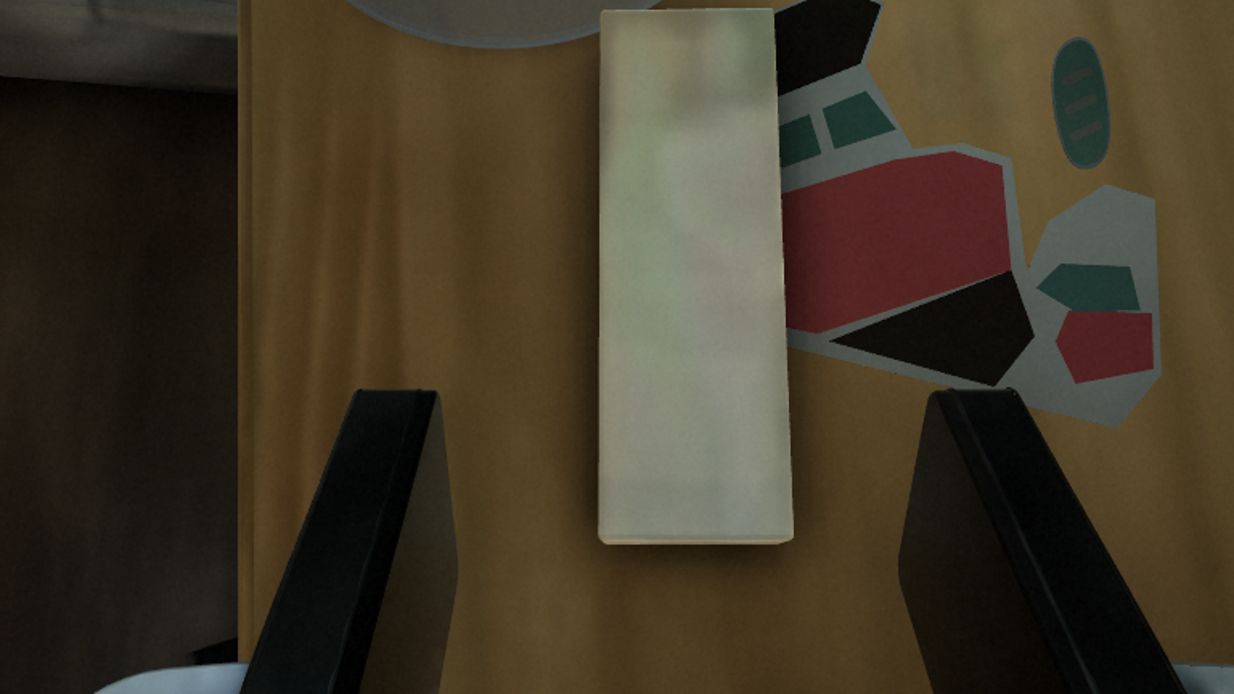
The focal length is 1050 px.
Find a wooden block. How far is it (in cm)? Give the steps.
Position in the image: (659, 130)
Endpoints: (695, 10), (695, 544)
Size in the image = 544 − 10 = 534 px
Actual size ≈ 7.6 cm
Distance = focal length × actual size ÷ size in the image = 1050 × 7.6 ÷ 534 = 14.9 cm
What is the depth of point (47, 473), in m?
1.108
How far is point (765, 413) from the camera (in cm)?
13.9
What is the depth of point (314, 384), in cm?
15.7
